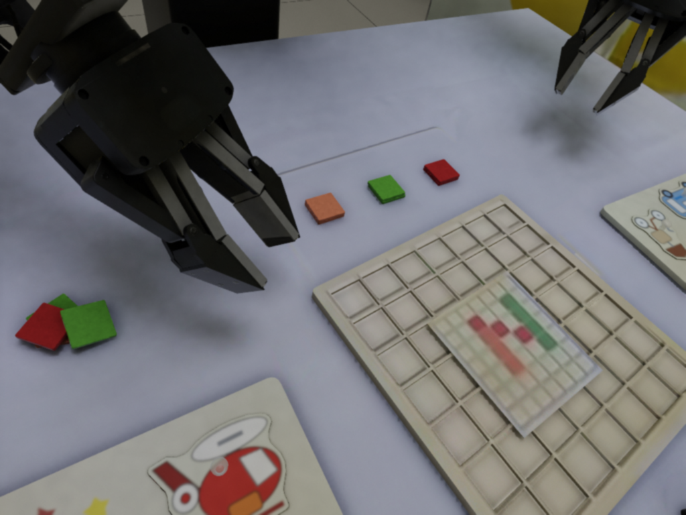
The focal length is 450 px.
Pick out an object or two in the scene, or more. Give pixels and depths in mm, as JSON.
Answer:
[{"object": "wooden vehicle puzzle board", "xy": [619, 208], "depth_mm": 442}, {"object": "red square tile", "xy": [442, 165], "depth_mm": 443}, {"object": "pattern card", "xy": [521, 367], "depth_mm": 312}, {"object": "green square tile", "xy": [80, 326], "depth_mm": 281}]

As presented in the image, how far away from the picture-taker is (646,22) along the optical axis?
40.5cm

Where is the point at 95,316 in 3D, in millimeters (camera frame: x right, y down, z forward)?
(-158, 38, 288)

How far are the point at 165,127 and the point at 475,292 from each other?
24.5 centimetres

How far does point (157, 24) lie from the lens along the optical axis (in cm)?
63.4

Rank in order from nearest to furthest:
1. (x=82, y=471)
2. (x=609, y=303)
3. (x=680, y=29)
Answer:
(x=82, y=471), (x=609, y=303), (x=680, y=29)

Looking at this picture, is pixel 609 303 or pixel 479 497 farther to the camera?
pixel 609 303

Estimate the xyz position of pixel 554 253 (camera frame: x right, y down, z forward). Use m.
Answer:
(0.184, -0.003, 0.393)

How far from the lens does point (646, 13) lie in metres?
0.404

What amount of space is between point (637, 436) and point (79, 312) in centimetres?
36.9

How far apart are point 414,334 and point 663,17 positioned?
360 mm

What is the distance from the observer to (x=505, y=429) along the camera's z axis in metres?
0.285

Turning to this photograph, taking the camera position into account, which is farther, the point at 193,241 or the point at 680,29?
the point at 680,29

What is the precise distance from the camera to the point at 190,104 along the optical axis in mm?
224

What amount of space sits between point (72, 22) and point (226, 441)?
21.6 cm

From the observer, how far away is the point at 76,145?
0.210 m

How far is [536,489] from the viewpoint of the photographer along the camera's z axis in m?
0.268

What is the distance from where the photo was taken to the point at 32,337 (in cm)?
27.3
